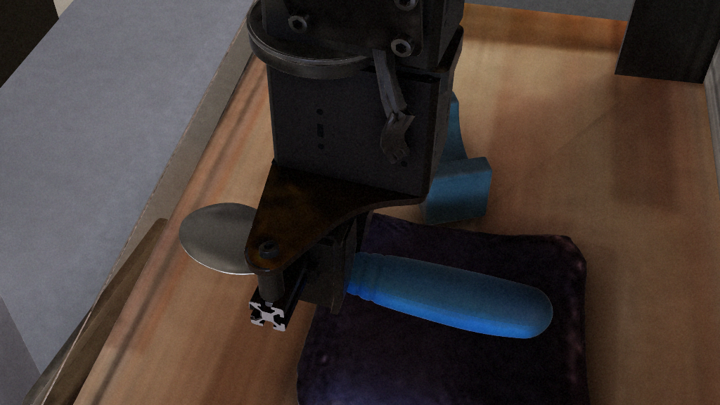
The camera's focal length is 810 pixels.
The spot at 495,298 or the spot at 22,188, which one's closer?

The spot at 495,298 sits closer.

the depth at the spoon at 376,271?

About 27.7 cm from the camera.

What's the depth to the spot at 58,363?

The camera is 33.3 cm from the spot at 58,363.

